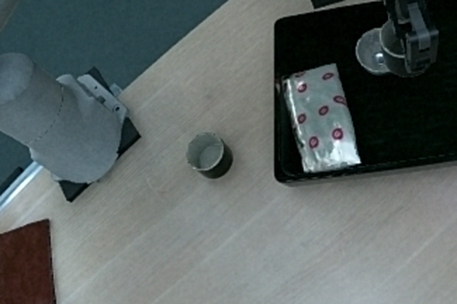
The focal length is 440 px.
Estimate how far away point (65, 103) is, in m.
0.59
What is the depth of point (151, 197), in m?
0.64
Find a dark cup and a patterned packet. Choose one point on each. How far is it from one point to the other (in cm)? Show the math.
Dark cup: pixel (210, 155), depth ≈ 64.2 cm
Patterned packet: pixel (308, 97), depth ≈ 59.2 cm
Offset in the image plane ≈ 16.4 cm
Depth offset = 64.2 - 59.2 = 5.0 cm
Total distance = sqrt(offset in the image plane^2 + depth offset^2) = sqrt(16.4^2 + 5.0^2) = 17.1 cm
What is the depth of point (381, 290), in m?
0.50
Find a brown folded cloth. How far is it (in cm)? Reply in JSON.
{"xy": [16, 282], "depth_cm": 62.9}
